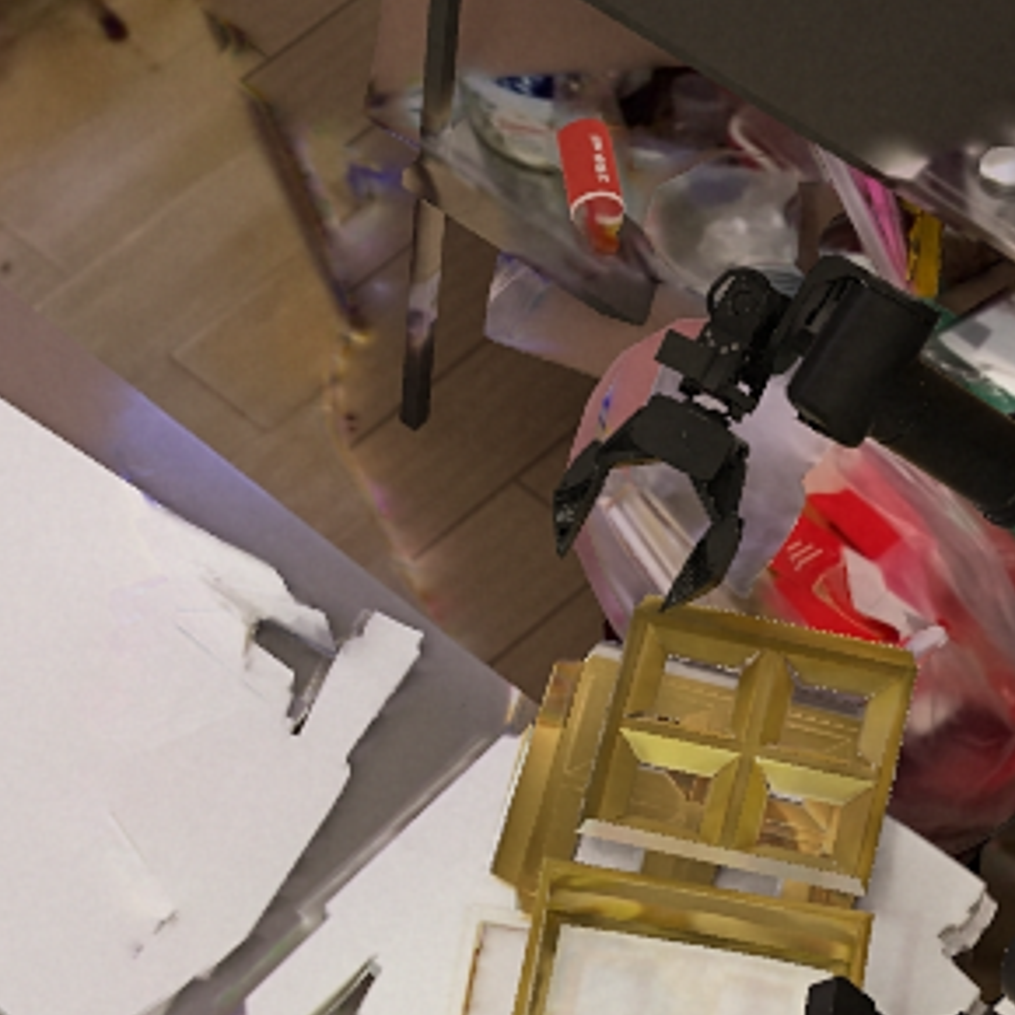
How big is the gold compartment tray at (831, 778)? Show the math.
Real size: about 24.1 cm
Opposite edges: (606, 711), (895, 774)
Size in the image = sqrt((895 - 606)^2 + (774 - 711)^2) = 296 px
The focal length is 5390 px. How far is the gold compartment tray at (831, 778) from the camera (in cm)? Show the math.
Depth = focal length * real size / size in the image = 5390 * 24.1 / 296 = 438.8 cm
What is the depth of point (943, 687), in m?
4.760
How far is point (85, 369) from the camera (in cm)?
474.6
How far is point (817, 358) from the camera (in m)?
4.256
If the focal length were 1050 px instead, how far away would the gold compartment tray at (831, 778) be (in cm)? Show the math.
Depth = focal length * real size / size in the image = 1050 * 24.1 / 296 = 85.5 cm
